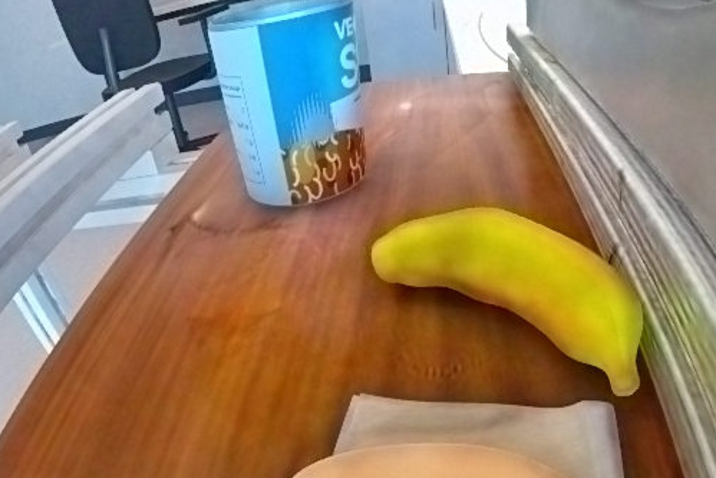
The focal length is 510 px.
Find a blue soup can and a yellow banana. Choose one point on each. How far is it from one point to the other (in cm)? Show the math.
Blue soup can: pixel (284, 155), depth ≈ 20.5 cm
Yellow banana: pixel (600, 332), depth ≈ 11.8 cm
Offset across the image ≈ 11.5 cm
Depth offset = 20.5 - 11.8 = 8.7 cm
Straight-line distance = sqrt(offset across the image^2 + depth offset^2) = sqrt(11.5^2 + 8.7^2) = 14.4 cm
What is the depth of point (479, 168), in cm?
23.2
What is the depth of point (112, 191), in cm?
33.6
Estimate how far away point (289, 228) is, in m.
0.207
